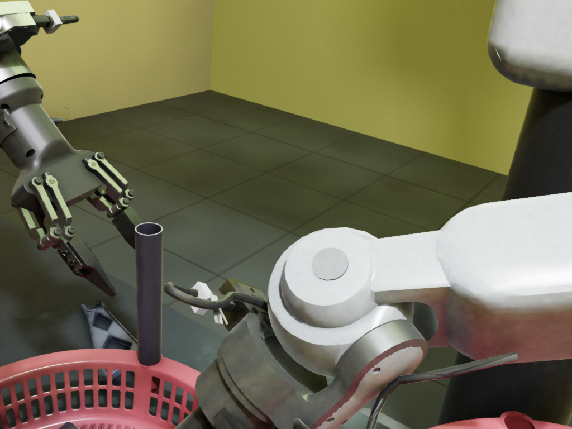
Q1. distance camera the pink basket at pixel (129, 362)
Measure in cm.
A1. 55.4

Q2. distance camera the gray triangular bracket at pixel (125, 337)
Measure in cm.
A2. 68.0

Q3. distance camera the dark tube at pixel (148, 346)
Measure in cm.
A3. 54.1

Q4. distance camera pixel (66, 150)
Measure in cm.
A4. 51.6

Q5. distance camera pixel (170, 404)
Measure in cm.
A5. 55.1

